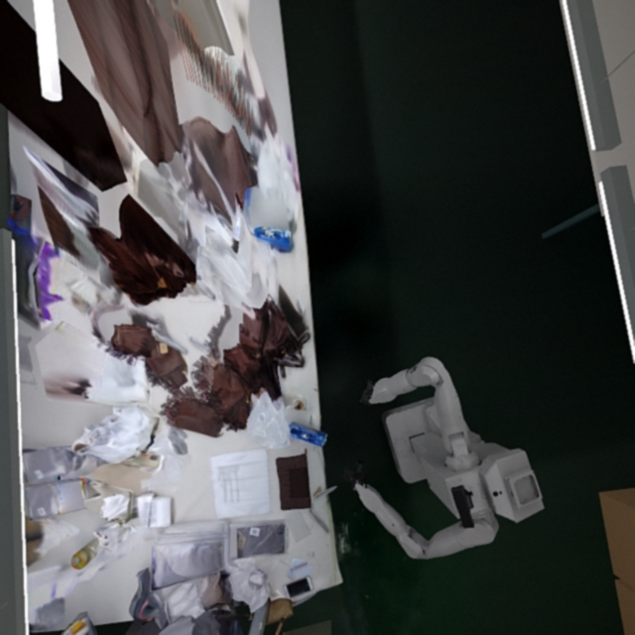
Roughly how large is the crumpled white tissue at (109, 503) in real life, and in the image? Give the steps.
Real size: about 27.0 cm
Opposite edges: (82, 497), (131, 509)
Size in the image = sqrt((131 - 82)^2 + (509 - 497)^2) = 50 px
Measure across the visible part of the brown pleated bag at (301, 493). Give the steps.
Real size: about 30.0 cm
Opposite edges: (279, 496), (332, 490)
Size in the image = sqrt((332 - 279)^2 + (496 - 490)^2) = 53 px
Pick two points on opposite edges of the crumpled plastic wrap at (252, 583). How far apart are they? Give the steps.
Real size: about 19.2 cm
Opposite edges: (232, 589), (266, 580)
Size in the image = sqrt((266 - 232)^2 + (589 - 580)^2) = 35 px
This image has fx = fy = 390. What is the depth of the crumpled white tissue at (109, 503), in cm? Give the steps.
Depth = focal length * real size / size in the image = 390 * 27.0 / 50 = 210.6 cm
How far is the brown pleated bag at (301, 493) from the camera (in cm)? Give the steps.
Depth = focal length * real size / size in the image = 390 * 30.0 / 53 = 220.8 cm
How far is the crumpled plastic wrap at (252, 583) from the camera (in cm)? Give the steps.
Depth = focal length * real size / size in the image = 390 * 19.2 / 35 = 213.9 cm
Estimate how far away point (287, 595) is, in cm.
216.9
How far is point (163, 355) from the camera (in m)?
2.269
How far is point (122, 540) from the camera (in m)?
2.167
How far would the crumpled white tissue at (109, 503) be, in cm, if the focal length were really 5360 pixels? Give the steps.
Depth = focal length * real size / size in the image = 5360 * 27.0 / 50 = 2894.4 cm
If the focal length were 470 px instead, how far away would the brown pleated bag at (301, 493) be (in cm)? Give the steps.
Depth = focal length * real size / size in the image = 470 * 30.0 / 53 = 266.0 cm
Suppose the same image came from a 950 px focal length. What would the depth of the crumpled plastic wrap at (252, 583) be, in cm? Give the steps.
Depth = focal length * real size / size in the image = 950 * 19.2 / 35 = 521.1 cm
